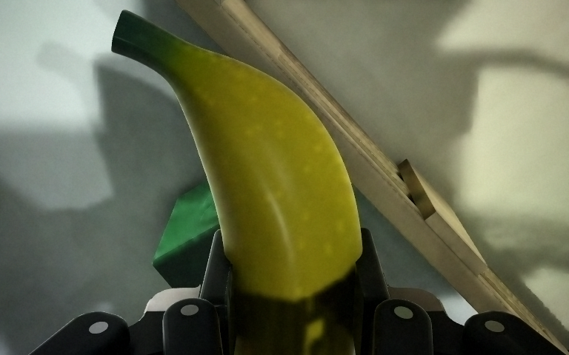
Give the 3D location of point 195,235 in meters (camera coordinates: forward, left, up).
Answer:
(0.193, 0.031, -0.020)

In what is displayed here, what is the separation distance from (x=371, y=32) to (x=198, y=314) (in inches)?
5.19

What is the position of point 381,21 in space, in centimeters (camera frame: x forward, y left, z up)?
(20.5, -3.6, 5.8)

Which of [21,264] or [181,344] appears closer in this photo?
[181,344]

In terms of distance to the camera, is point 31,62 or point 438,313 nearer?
point 438,313

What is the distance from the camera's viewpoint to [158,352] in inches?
4.54

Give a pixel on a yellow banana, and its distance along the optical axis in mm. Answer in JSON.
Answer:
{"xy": [304, 178], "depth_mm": 128}

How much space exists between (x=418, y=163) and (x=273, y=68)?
0.091m

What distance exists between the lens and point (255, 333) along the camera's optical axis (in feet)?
0.467

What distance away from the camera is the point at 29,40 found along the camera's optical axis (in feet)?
0.695

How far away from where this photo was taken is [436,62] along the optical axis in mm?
211

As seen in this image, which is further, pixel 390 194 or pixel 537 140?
pixel 537 140

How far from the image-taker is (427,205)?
0.618ft

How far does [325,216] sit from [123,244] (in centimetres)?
14.3

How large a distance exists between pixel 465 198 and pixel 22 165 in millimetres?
188

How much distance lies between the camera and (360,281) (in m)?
0.134

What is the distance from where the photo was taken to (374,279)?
0.443 ft

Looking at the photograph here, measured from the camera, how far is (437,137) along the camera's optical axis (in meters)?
0.223
